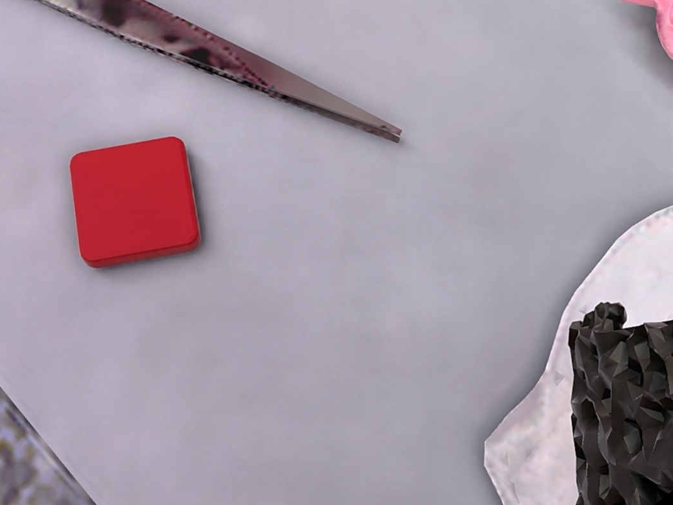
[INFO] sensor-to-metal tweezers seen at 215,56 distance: 21 cm
